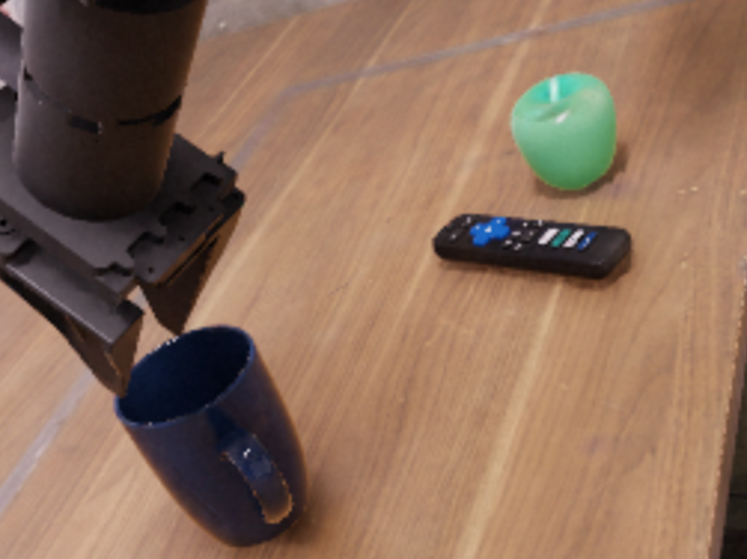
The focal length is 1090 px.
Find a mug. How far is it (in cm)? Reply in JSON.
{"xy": [209, 456], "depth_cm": 56.3}
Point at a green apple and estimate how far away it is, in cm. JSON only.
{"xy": [569, 117], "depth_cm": 72.0}
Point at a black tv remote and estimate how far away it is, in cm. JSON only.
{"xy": [459, 242], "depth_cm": 74.2}
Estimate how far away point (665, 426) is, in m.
0.561
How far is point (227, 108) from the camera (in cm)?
119.0
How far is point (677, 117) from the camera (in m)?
0.795
